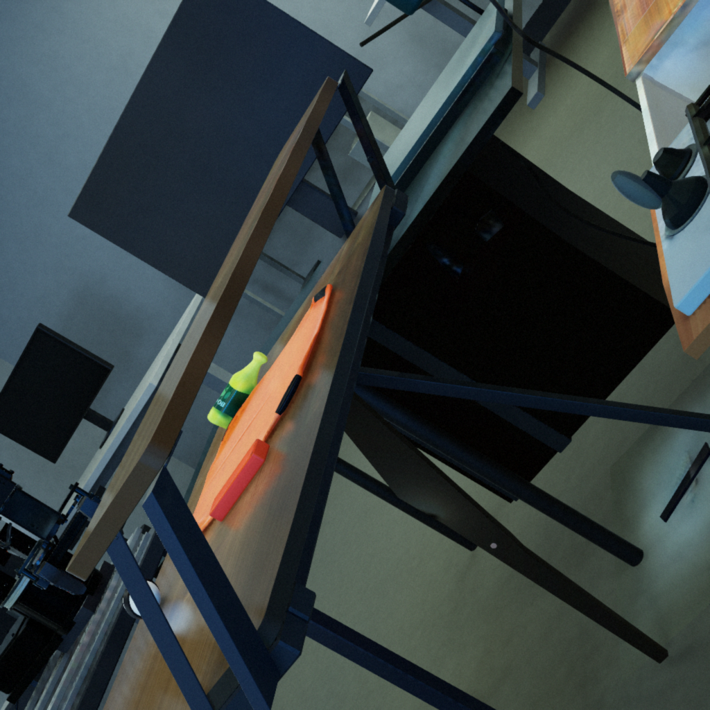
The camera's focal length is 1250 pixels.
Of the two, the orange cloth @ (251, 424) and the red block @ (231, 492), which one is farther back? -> The orange cloth.
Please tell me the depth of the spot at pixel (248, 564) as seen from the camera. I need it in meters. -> 0.97 meters.
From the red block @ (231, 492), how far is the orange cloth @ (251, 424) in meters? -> 0.21 meters.
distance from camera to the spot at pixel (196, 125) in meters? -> 2.19 meters.
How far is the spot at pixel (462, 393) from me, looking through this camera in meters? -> 1.58 meters.
